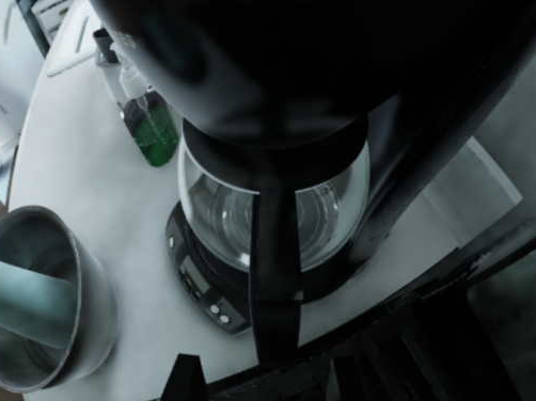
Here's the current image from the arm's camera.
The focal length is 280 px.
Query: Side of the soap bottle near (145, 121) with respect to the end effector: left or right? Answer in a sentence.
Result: It's left for the soap bottle near (145, 121).
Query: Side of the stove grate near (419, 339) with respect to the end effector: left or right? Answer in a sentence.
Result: It's right for the stove grate near (419, 339).
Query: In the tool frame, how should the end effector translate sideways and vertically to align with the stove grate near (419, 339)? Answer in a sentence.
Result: You'd move 14.1 cm to the right and 11.7 cm down.
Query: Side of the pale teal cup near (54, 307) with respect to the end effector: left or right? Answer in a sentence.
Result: It's left for the pale teal cup near (54, 307).
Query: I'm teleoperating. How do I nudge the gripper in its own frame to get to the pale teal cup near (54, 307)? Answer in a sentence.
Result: Using the gripper's own axes, the move from the fingertips to the pale teal cup near (54, 307) is 22.6 cm to the left, 9.2 cm down and 11.9 cm forward.
